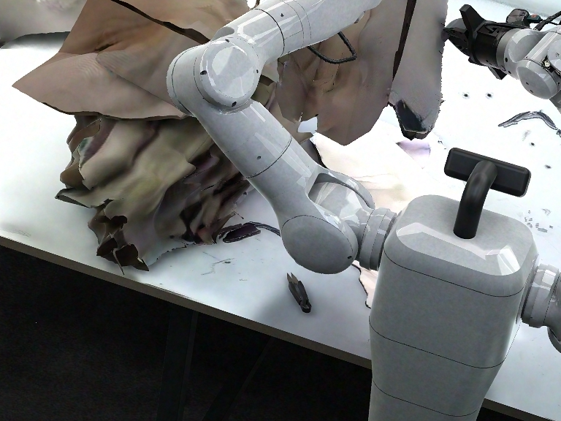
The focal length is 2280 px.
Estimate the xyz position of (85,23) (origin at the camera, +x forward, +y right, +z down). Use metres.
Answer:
(3.916, -0.336, -0.321)

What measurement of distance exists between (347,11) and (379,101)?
0.202 metres

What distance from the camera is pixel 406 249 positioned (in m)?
3.276

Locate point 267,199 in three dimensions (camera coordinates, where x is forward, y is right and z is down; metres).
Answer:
(3.370, -0.019, -0.017)

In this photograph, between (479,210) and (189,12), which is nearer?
(479,210)

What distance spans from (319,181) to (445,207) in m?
0.198

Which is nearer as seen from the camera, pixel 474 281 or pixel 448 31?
pixel 474 281

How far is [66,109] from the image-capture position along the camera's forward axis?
3.818m

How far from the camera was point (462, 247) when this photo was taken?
10.747ft

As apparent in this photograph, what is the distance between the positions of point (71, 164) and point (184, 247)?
0.782 ft

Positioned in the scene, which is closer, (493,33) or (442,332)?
(442,332)

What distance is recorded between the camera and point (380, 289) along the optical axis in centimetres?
333.4

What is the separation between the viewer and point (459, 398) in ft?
11.109

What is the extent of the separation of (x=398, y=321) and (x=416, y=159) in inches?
34.90

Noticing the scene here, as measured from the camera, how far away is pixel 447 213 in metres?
3.338

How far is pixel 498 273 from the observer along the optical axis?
3.252m

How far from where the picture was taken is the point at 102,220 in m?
3.779
